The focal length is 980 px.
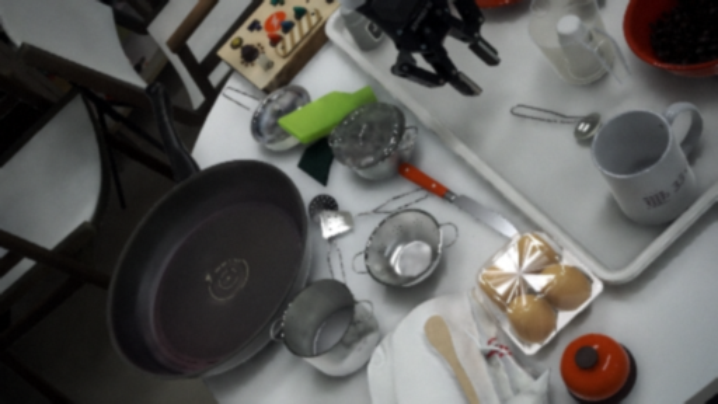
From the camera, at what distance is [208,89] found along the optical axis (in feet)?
6.637

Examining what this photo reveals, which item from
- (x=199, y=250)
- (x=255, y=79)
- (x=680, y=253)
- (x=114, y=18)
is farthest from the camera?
(x=114, y=18)

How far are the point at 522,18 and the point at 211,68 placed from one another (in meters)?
0.908

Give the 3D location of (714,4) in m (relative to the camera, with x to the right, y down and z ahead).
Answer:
(0.404, -0.224, 1.107)

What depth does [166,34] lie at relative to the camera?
7.799 ft

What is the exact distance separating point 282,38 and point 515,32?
37.2 cm

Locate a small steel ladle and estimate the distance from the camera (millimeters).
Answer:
[585, 129], 1113 millimeters

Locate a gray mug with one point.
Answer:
(647,195)

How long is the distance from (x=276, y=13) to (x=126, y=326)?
52.5cm

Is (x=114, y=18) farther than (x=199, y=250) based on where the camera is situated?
Yes

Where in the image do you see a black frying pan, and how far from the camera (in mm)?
[191,288], 1306 mm

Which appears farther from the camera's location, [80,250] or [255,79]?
[80,250]

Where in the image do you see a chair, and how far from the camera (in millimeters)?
[53,156], 2264 millimeters

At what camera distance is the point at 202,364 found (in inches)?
48.32

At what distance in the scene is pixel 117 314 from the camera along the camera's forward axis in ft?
4.244

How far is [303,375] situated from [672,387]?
42.6 cm

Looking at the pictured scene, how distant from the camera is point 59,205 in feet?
7.142

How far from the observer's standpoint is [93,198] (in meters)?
2.084

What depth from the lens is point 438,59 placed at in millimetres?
1096

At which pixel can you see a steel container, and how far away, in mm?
[330, 319], 1165 mm

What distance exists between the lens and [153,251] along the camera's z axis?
4.456 ft

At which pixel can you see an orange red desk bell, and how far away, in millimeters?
(586, 355), 928 millimeters

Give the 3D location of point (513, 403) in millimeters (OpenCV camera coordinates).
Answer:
(151, 196, 950)
